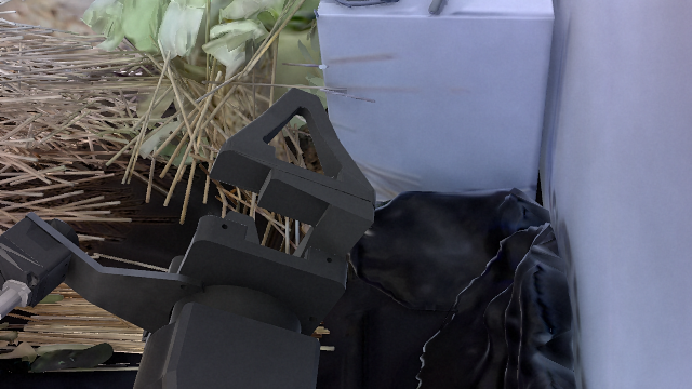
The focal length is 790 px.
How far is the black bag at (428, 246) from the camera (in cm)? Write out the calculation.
Physical size ~ 13.8 cm
Edge pixels: (379, 290), (494, 189)
Size in the image = sqrt((494 - 379)**2 + (290 - 189)**2) = 153 px
Depth = focal length * physical size / size in the image = 790 * 13.8 / 153 = 71.3 cm
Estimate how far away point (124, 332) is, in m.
0.670
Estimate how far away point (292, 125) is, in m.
0.779
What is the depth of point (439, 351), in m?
0.635
